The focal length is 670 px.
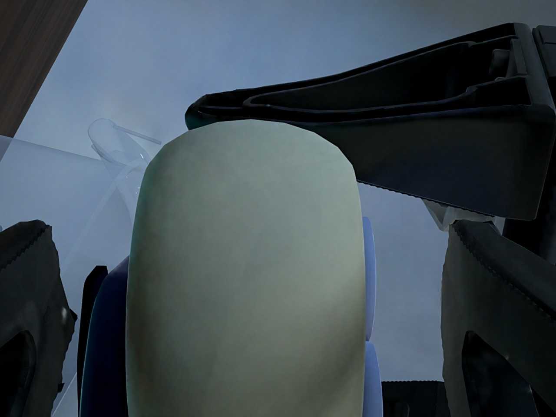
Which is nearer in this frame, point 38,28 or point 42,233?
point 42,233

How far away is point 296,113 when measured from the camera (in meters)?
0.135

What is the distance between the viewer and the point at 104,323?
4.10 inches

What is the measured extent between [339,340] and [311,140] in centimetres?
2.7

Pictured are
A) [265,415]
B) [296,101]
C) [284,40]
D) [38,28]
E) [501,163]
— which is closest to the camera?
[265,415]

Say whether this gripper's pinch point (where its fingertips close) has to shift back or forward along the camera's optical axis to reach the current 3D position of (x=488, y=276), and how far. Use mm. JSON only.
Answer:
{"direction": "back", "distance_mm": 19}

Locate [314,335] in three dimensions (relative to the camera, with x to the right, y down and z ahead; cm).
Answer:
(0.4, 1.5, 7.6)

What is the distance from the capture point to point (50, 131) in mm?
413

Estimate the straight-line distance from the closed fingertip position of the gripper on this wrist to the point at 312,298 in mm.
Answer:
12

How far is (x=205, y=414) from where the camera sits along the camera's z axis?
76 mm

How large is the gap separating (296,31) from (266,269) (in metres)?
0.363

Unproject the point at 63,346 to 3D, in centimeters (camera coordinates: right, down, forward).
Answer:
(-2.7, 1.7, 8.3)

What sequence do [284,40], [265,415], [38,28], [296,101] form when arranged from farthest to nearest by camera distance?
[284,40] → [38,28] → [296,101] → [265,415]

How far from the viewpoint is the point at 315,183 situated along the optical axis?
0.269 ft

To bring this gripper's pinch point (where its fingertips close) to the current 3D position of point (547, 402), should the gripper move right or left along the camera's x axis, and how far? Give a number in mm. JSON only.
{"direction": "right", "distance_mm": 25}

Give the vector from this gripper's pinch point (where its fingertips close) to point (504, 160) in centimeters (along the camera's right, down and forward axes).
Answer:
(4.0, -1.5, 2.1)

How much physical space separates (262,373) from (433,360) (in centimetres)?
32.9

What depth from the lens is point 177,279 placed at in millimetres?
76

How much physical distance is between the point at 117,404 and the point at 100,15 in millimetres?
369

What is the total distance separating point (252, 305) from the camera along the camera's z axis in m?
0.075

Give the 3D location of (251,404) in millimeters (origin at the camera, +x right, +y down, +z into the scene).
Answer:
(-3, 22, 75)

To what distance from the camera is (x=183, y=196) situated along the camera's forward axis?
3.16 inches

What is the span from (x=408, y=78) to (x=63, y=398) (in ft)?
0.801

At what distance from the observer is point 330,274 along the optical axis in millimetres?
78

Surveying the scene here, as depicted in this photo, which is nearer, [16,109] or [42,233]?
[42,233]

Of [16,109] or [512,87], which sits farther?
[16,109]
